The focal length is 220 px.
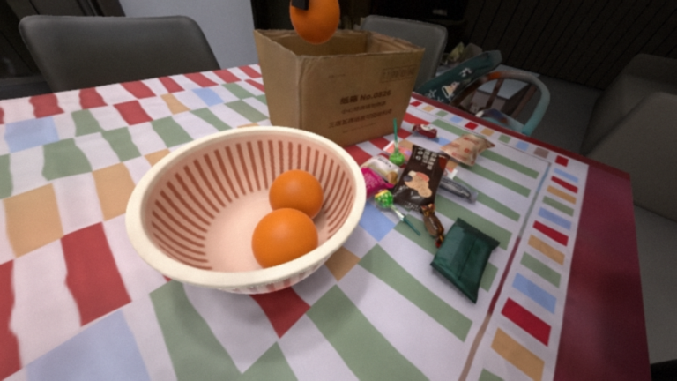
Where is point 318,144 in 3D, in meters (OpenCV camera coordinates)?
(-0.023, -0.054, 0.259)

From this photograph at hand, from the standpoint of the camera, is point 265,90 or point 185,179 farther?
point 265,90

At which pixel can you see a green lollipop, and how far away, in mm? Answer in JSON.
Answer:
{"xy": [384, 195], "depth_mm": 290}

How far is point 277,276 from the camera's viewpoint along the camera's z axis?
13.8cm

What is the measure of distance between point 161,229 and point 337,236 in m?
0.145

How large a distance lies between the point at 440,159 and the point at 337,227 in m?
0.206

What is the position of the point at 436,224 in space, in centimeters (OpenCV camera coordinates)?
(11.9, 4.1, 27.0)

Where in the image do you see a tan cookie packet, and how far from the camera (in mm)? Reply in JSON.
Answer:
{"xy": [472, 148], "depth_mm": 383}

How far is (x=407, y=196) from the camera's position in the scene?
308 millimetres

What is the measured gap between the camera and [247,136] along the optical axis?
0.851 feet

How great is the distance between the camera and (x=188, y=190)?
0.229 m

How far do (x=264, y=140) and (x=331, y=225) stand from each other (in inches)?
5.08

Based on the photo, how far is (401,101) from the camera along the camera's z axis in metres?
0.407

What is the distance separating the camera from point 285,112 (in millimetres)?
346

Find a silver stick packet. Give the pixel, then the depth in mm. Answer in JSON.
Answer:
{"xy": [462, 188], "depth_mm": 327}

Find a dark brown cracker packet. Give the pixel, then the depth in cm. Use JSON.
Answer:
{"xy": [417, 180], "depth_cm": 32.0}

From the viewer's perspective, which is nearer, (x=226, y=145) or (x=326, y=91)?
(x=226, y=145)

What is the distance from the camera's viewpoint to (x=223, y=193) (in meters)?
0.267

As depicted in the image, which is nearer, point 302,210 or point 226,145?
point 302,210

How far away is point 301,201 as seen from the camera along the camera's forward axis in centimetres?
22.8

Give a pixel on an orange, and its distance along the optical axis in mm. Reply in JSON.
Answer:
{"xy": [307, 26], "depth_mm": 264}

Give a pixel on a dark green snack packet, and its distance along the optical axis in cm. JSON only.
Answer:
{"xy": [464, 240], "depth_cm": 26.2}
